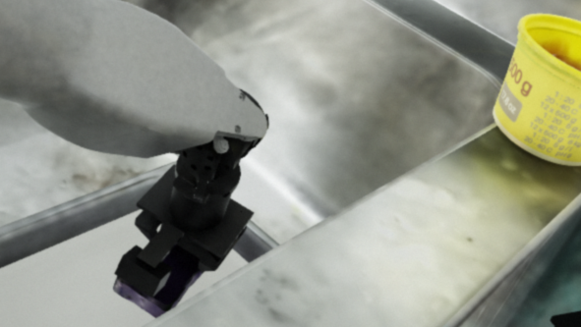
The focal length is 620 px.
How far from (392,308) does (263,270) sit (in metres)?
0.075

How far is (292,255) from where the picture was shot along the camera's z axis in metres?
0.362

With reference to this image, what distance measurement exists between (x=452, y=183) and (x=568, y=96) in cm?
11.4

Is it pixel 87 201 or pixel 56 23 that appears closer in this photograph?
pixel 56 23

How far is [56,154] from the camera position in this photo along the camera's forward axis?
842 mm

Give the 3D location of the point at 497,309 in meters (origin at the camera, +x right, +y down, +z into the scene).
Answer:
(0.157, 0.110, 0.465)

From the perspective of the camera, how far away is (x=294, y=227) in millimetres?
820

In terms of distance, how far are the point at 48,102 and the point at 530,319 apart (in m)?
0.512

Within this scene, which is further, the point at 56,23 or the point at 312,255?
the point at 56,23

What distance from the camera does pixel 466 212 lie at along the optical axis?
429 millimetres

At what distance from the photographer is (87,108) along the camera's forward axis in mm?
428

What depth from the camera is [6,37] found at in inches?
14.81

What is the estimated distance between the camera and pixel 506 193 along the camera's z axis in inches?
17.96

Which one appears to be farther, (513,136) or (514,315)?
(514,315)

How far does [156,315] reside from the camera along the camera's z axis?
25.11 inches

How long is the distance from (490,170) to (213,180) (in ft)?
0.838

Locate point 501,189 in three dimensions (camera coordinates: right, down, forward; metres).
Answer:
(0.159, 0.019, 0.460)
